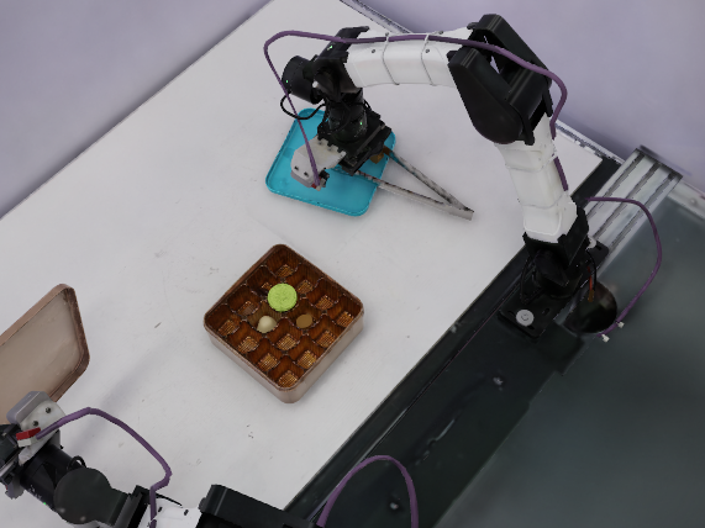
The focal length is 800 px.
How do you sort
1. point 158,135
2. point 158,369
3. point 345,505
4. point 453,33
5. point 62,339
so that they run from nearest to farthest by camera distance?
point 453,33 < point 62,339 < point 345,505 < point 158,369 < point 158,135

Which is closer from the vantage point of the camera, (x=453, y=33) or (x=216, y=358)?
(x=453, y=33)

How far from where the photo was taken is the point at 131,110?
57.90 inches

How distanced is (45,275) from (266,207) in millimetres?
382

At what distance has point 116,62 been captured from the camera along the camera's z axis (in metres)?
1.367

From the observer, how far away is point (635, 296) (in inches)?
47.96

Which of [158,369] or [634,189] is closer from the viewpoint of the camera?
[158,369]

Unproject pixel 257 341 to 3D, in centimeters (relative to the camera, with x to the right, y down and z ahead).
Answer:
(-14.6, 11.9, 122.6)

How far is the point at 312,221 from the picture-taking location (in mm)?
1338

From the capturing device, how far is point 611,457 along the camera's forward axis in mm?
1138

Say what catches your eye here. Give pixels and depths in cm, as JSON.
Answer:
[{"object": "brown divided insert", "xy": [288, 342], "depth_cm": 122.8}, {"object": "brown box", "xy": [295, 394], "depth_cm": 115.9}]

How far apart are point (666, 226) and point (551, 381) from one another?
338mm

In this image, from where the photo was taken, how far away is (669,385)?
1186 mm

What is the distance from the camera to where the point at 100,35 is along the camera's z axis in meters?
1.301

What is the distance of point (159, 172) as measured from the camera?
139.6 cm

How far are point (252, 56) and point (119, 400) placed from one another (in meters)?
0.701

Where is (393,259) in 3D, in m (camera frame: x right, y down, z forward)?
(0.066, -0.007, 1.299)

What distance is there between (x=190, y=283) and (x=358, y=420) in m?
0.355
